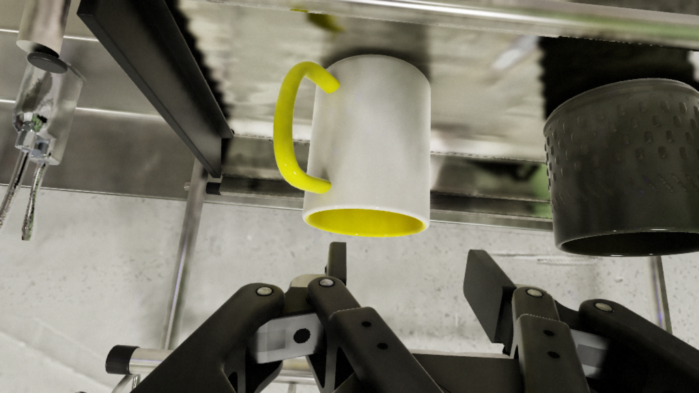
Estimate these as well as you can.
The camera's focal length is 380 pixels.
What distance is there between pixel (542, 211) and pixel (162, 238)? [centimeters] 41.1
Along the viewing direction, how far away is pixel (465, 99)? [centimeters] 28.8
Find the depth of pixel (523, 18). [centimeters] 17.7
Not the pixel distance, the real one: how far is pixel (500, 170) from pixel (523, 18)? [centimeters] 23.0
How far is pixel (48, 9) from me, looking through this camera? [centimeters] 16.8
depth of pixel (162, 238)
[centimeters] 42.9
